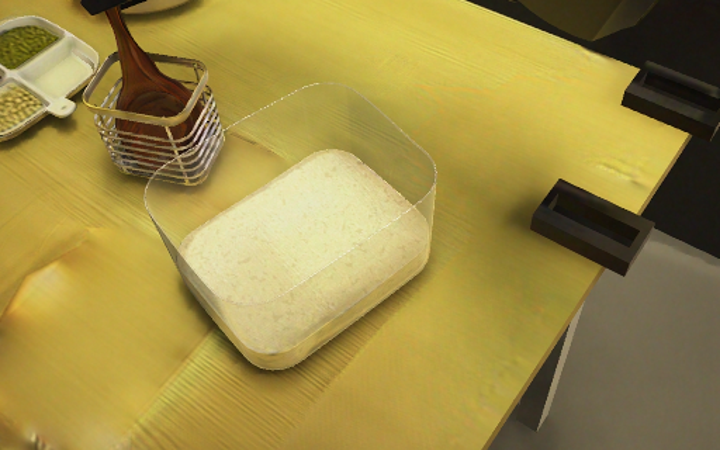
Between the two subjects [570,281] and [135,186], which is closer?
[570,281]

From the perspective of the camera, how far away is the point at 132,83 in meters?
0.716

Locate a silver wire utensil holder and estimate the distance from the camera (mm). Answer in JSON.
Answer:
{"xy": [127, 165], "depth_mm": 766}

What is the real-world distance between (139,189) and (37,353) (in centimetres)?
18.1

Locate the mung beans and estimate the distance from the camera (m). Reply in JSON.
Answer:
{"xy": [13, 42], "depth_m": 0.878}

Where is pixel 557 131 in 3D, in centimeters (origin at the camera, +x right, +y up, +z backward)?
(19.1, 9.0, -77.0)

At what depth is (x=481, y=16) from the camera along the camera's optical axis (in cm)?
87.7

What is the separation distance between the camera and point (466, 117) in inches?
31.05

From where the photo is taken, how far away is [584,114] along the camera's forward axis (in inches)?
30.76

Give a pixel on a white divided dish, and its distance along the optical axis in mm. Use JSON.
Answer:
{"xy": [55, 72], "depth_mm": 860}

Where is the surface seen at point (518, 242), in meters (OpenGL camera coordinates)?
(0.138, -0.015, -0.697)

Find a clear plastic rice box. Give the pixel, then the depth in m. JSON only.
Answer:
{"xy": [307, 118], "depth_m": 0.696}

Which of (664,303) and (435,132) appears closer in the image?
(435,132)

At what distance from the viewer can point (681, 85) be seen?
0.772 meters

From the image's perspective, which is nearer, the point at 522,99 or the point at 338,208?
the point at 338,208

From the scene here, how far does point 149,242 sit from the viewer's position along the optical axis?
0.721 metres

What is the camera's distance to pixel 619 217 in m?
0.681

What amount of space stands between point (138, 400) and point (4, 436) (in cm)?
10.4

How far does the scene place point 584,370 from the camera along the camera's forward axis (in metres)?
1.418

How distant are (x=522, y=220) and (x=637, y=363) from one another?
2.721 feet

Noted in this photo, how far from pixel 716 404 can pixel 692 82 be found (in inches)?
31.40
